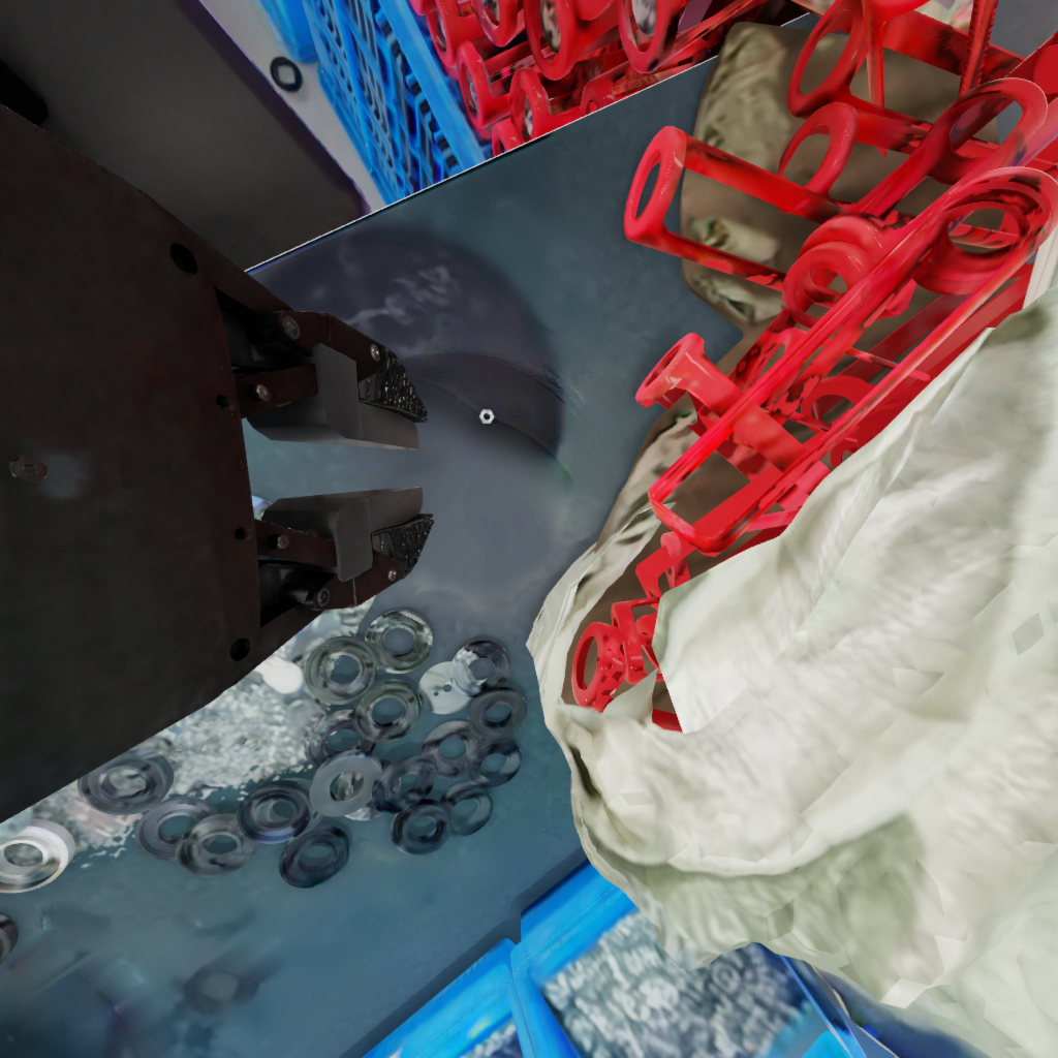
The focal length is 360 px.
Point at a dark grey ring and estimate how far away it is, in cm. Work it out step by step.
Pixel: (492, 732)
Opposite edges: (468, 713), (526, 713)
Apparent size = 526 - 468 = 58 px
Physical size: about 4.8 cm
Distance = focal length * physical size / apparent size = 360 * 4.8 / 58 = 29.8 cm
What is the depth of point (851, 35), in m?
0.222
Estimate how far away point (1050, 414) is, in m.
0.168
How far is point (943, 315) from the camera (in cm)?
32.6
